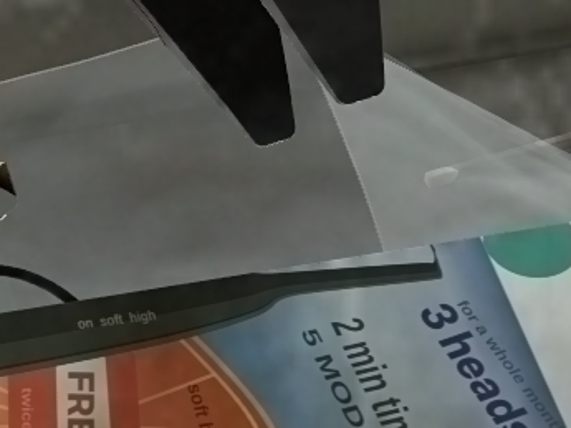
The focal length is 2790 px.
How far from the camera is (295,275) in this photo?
691 millimetres

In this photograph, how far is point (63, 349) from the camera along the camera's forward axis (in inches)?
26.35

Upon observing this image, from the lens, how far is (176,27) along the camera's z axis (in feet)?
2.352

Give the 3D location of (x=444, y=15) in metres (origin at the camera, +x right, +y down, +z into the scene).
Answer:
(0.049, -0.062, 0.872)

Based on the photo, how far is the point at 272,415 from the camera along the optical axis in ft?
2.156

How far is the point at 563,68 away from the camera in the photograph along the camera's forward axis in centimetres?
87.3

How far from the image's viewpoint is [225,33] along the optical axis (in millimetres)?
719

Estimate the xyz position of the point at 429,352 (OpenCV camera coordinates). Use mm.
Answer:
(35, 34, 674)

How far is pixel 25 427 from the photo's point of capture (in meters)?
0.651

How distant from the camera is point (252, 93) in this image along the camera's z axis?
2.352 feet

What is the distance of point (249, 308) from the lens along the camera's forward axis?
0.682 meters

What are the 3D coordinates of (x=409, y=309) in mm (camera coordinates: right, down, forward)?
(30, 23, 684)
